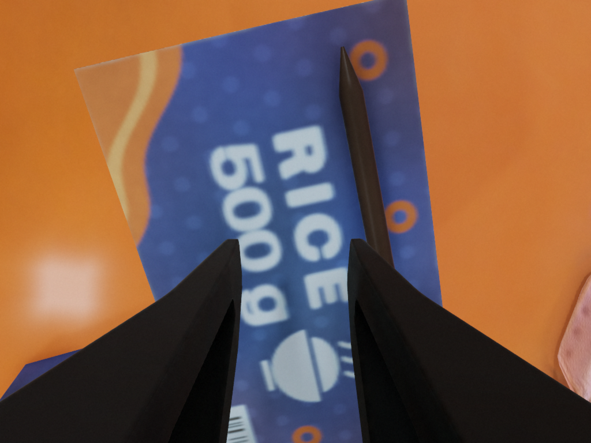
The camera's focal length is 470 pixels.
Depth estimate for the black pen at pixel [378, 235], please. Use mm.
164mm
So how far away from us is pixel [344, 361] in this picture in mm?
189mm
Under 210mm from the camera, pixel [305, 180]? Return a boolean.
True
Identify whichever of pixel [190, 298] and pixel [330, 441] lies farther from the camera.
Pixel [330, 441]
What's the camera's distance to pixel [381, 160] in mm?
163mm
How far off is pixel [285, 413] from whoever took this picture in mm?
197mm
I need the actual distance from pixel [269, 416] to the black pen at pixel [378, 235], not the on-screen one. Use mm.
92mm
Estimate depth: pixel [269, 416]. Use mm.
197mm
